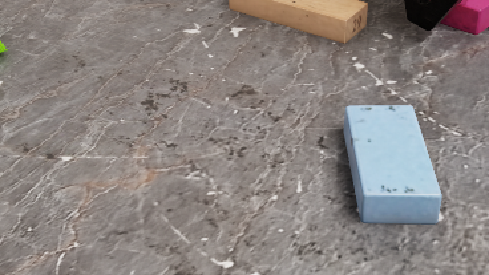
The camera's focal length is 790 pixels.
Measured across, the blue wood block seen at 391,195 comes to 3.0 centimetres.
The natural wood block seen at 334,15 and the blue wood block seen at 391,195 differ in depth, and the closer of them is the blue wood block.
